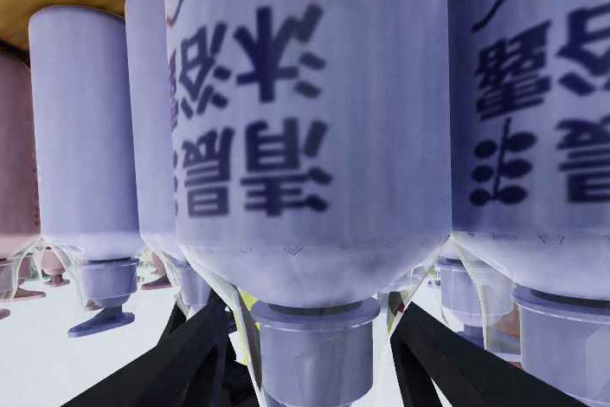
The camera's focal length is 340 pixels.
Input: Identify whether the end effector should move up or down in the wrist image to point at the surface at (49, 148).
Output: up
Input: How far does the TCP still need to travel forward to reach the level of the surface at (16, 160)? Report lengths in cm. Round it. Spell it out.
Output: eighteen centimetres
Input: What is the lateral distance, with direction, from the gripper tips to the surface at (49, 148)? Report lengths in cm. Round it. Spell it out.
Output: sixteen centimetres to the left
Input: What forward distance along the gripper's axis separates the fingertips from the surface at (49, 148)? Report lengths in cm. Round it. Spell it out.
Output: thirteen centimetres
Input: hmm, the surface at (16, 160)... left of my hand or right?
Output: left
